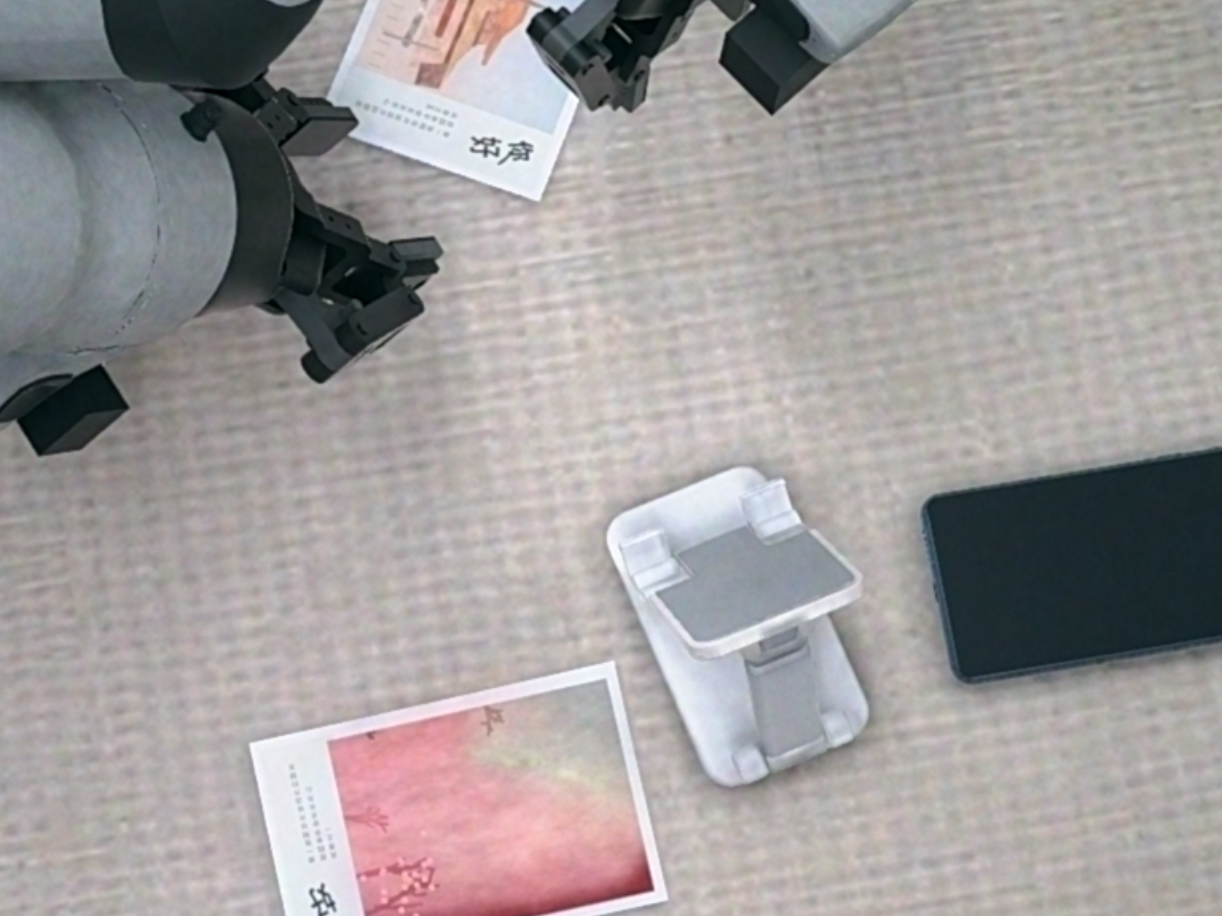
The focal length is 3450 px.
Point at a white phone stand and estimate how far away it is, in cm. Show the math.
Position in the image: (781, 703)
Opposite edges: (700, 481), (818, 754)
Size in the image = √((818 - 700)² + (754 - 481)²) = 297 px
Actual size ≈ 11.3 cm
Depth = focal length × actual size / size in the image = 3450 × 11.3 / 297 = 131.3 cm
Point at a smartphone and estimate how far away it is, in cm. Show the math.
Position in the image: (1002, 567)
Opposite edges: (1130, 462), (1162, 654)
Size in the image = √((1162 - 1130)² + (654 - 462)²) = 195 px
Actual size ≈ 7.4 cm
Depth = focal length × actual size / size in the image = 3450 × 7.4 / 195 = 130.9 cm
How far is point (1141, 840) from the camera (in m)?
1.29
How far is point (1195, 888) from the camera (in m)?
1.28
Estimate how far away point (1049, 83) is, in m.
1.35
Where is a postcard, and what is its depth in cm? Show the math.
Position in the image: (367, 880)
Opposite edges: (274, 862), (640, 780)
Size in the image = √((640 - 274)² + (862 - 780)²) = 375 px
Actual size ≈ 13.8 cm
Depth = focal length × actual size / size in the image = 3450 × 13.8 / 375 = 127.0 cm
